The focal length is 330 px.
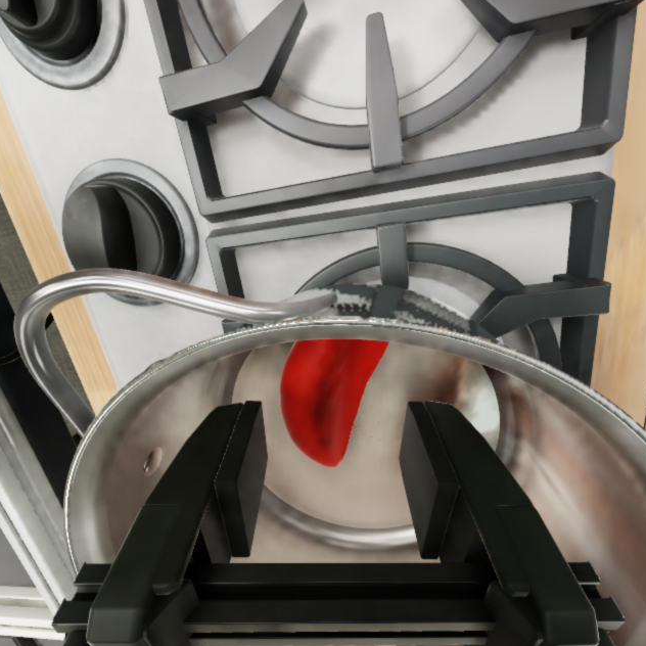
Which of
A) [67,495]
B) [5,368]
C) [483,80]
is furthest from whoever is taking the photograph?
[5,368]

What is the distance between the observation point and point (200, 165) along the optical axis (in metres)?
0.113

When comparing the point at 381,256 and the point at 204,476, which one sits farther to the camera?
the point at 381,256

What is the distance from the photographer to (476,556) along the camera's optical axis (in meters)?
0.067

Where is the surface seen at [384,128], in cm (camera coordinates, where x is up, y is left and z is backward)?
(5.6, -1.8, -9.3)

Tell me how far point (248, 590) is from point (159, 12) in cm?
15.5

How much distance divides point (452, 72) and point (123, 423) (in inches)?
5.24

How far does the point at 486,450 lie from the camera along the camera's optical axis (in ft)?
0.249

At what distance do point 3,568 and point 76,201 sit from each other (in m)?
0.389

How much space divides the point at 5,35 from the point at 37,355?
0.130 m

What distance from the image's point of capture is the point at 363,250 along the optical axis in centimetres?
11.2

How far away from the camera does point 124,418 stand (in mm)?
62

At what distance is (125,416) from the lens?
0.062 m

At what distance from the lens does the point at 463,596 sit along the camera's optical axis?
0.061m

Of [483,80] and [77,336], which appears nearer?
[483,80]

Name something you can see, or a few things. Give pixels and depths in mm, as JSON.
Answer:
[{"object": "red vegetable", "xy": [318, 367], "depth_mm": 97}]

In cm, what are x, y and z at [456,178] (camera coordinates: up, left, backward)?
(4.9, -4.5, -11.0)

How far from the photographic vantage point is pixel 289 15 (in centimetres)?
8.8
